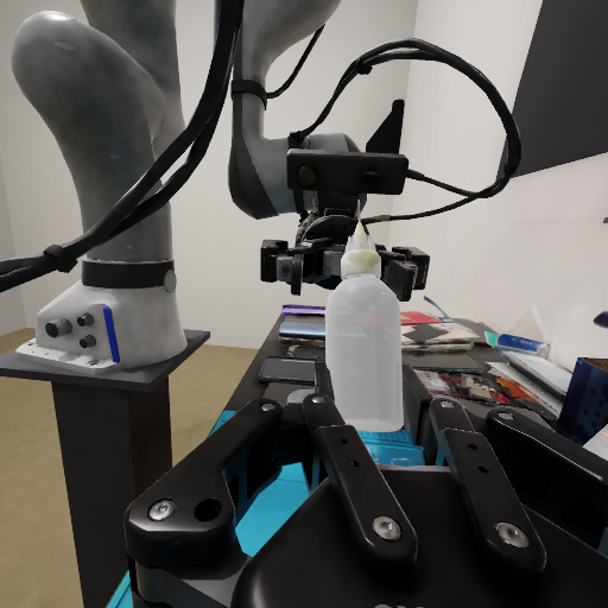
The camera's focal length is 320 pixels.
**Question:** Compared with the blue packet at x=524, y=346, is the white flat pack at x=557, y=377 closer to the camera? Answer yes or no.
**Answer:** Yes

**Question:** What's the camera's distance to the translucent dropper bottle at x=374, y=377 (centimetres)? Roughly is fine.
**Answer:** Around 14 centimetres

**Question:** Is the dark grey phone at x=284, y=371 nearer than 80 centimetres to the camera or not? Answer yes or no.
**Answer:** Yes

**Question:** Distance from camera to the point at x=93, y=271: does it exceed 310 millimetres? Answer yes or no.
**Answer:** Yes

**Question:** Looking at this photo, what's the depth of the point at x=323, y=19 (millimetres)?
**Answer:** Around 395 millimetres

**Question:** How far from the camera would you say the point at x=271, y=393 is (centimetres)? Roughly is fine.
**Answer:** Around 41 centimetres

